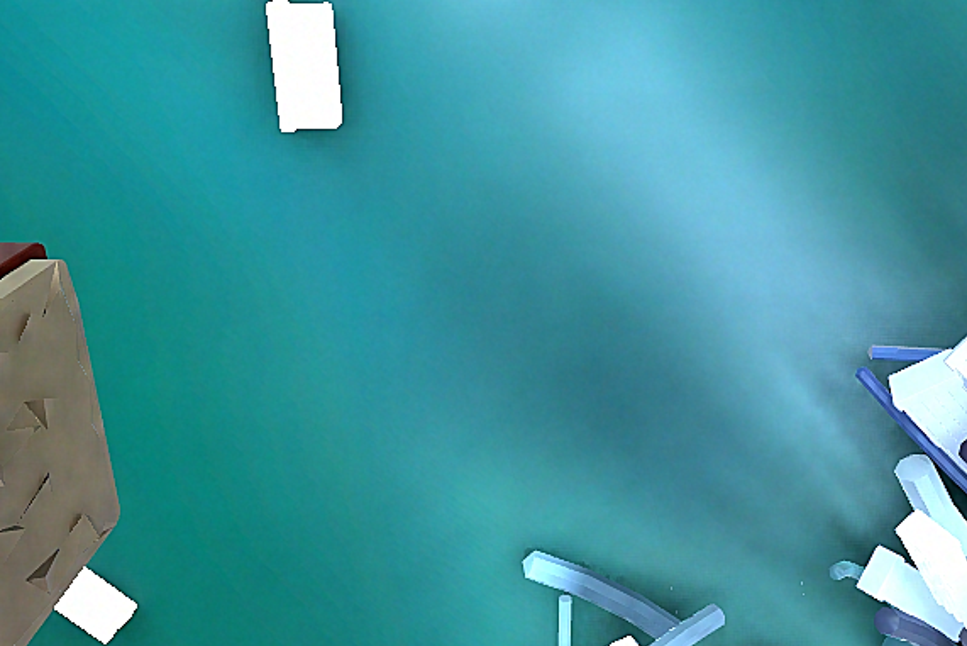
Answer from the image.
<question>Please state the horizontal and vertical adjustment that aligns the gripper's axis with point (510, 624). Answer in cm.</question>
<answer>1.4 centimetres left / 10.9 centimetres down</answer>
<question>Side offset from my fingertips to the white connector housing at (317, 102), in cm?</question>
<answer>4.4 centimetres left</answer>
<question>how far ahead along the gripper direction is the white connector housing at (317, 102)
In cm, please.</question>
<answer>9.6 centimetres</answer>
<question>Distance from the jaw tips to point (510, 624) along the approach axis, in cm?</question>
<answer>10.1 centimetres</answer>
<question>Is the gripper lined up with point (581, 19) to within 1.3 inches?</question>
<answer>yes</answer>
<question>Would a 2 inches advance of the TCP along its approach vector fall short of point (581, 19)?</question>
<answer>yes</answer>
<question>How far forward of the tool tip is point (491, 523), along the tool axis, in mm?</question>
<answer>101 millimetres</answer>
